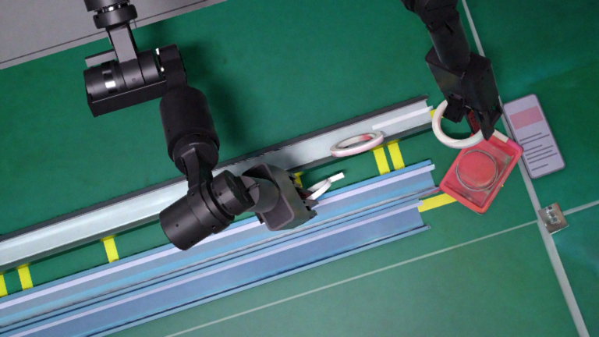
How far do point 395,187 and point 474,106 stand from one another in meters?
0.324

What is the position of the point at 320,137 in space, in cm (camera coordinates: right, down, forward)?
(4.1, -5.9, 151.1)

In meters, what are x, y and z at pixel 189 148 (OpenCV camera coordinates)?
(-0.146, -0.026, 1.033)

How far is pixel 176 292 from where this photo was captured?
1.474 meters

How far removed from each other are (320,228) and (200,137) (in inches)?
18.13

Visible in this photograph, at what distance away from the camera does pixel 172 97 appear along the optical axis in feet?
3.604

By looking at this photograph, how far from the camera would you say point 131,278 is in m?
1.480

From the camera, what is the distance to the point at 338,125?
1469 mm

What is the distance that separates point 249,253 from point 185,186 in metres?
0.190

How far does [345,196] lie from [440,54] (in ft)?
1.482

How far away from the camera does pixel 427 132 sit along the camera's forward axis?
1.503 metres

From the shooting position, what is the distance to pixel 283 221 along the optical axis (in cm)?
110.5

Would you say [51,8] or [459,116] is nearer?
[459,116]

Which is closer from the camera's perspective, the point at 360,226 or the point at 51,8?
the point at 360,226

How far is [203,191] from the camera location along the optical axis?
3.155 feet

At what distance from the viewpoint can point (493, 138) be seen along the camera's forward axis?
1.472 meters

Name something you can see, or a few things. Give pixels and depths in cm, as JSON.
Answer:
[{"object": "red plastic basket", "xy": [505, 148], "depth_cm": 148.4}, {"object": "blue rail", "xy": [122, 307], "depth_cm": 147.3}, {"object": "small square plate", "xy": [550, 214], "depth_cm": 147.4}, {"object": "white tape roll", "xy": [441, 107], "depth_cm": 139.0}, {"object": "silver metal rail", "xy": [88, 232], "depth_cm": 149.5}]
